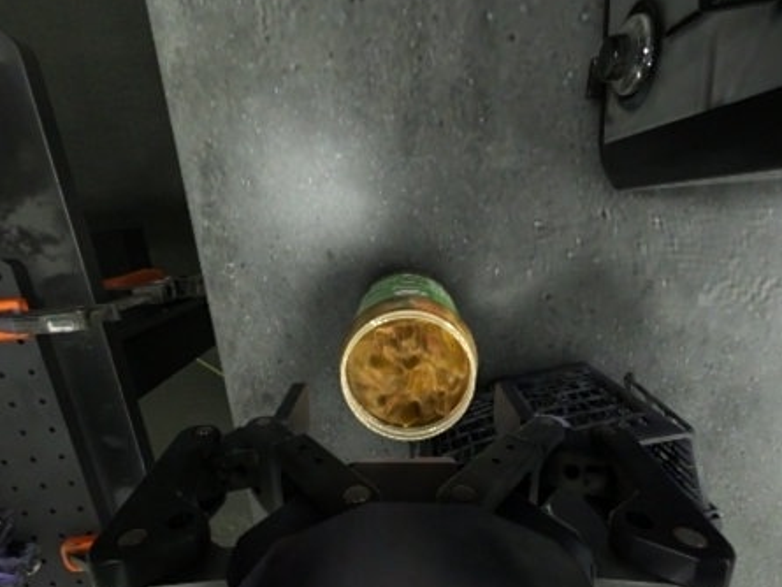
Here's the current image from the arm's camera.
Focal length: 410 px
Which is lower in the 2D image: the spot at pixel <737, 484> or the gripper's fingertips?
the spot at pixel <737, 484>
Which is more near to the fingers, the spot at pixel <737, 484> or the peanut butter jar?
the peanut butter jar
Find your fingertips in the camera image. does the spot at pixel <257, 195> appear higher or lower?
higher
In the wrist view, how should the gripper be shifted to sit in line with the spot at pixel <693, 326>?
0.227 meters right, then 0.003 meters up
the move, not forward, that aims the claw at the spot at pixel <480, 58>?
0.054 meters right, then 0.187 meters up
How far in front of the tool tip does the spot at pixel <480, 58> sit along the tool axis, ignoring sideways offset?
0.118 meters
